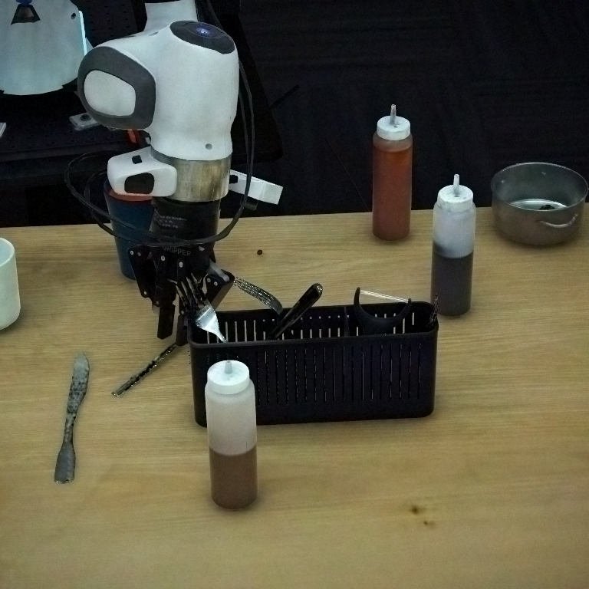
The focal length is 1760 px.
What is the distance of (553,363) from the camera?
1954mm

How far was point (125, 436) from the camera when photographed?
1.855 meters

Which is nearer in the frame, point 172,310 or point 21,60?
point 172,310

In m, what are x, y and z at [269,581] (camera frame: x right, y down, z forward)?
(-0.024, 0.271, 1.664)

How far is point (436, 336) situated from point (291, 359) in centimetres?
15.3

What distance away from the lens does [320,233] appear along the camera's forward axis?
2193 millimetres

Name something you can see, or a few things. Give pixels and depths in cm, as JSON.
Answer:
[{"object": "small metal pot", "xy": [521, 180], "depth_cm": 222.8}, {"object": "silver spoon", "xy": [156, 361], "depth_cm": 195.8}, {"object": "squeeze bottle", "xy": [455, 244], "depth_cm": 197.4}]

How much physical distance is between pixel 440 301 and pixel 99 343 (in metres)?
0.393

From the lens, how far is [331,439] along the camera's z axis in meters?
1.846

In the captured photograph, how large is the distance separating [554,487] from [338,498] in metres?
0.218

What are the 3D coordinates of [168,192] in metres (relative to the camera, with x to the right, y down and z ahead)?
(-0.134, -0.108, 1.869)

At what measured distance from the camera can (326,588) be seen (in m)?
1.655

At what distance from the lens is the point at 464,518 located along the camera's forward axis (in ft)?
5.693

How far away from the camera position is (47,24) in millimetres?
2269

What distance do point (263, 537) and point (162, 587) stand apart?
117mm

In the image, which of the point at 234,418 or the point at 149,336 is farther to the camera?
the point at 149,336

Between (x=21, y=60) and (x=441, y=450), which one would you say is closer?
(x=441, y=450)

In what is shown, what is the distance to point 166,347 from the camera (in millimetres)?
1991
